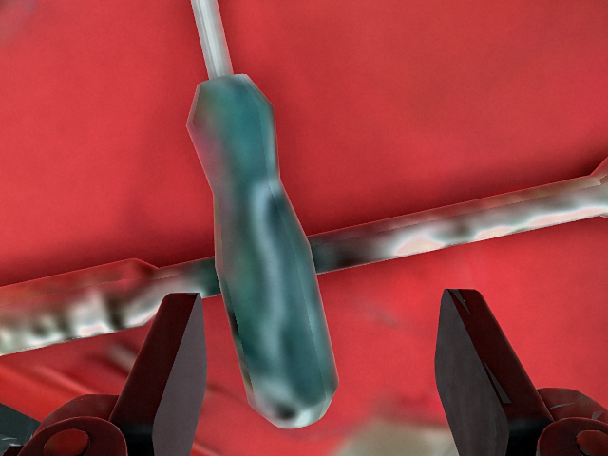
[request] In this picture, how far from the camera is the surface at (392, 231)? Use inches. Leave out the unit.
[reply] 6.9
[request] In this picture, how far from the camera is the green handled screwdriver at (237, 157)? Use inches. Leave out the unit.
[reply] 5.9
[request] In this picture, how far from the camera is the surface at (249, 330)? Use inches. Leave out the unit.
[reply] 6.1
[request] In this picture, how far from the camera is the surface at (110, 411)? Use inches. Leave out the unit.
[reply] 3.1
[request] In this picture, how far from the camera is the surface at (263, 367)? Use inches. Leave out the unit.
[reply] 6.1
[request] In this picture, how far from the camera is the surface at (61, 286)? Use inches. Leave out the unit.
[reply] 7.2
